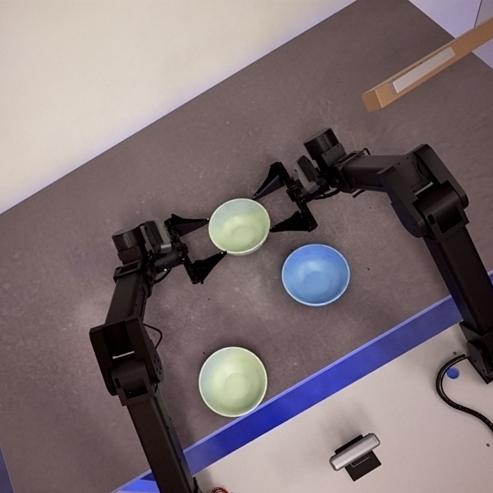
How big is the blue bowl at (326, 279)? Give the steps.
Real size: about 13.5 cm
Opposite edges: (281, 275), (349, 275)
Size in pixels = 349 - 281 = 68 px
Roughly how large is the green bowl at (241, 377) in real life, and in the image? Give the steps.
Real size: about 13.4 cm
Opposite edges: (208, 406), (257, 357)
Size in pixels = sqrt((257 - 208)^2 + (406 - 357)^2) = 69 px
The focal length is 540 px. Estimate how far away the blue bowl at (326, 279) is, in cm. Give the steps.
Distance from the camera = focal length * real size / size in pixels = 540 * 13.5 / 68 = 107.2 cm
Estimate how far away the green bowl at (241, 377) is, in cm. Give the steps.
Distance from the camera = focal length * real size / size in pixels = 540 * 13.4 / 69 = 104.9 cm
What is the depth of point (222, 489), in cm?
101.8
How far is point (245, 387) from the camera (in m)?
1.09
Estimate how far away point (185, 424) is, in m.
1.09
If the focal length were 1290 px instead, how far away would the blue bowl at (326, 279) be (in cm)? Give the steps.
Distance from the camera = focal length * real size / size in pixels = 1290 * 13.5 / 68 = 256.1 cm
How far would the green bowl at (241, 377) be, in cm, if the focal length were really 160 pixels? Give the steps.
Distance from the camera = focal length * real size / size in pixels = 160 * 13.4 / 69 = 31.1 cm
